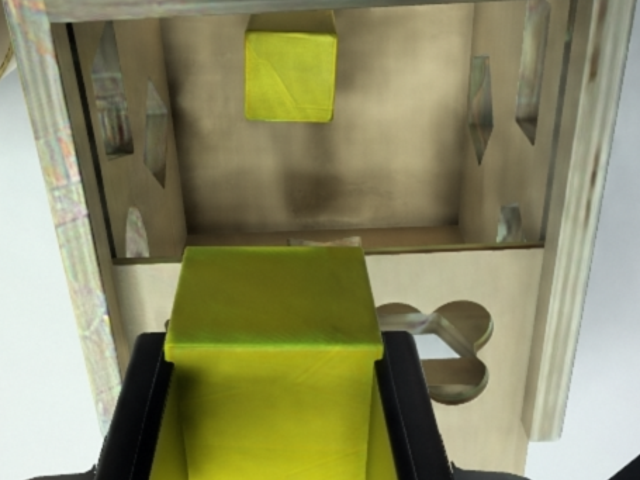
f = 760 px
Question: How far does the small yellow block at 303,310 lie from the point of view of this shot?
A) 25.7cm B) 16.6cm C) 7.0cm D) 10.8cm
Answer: D

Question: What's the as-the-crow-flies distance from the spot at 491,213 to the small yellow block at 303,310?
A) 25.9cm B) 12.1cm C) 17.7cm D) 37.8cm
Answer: C

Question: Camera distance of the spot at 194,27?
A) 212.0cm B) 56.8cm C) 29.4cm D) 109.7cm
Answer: C

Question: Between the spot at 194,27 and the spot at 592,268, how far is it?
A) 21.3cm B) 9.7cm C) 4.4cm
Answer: A

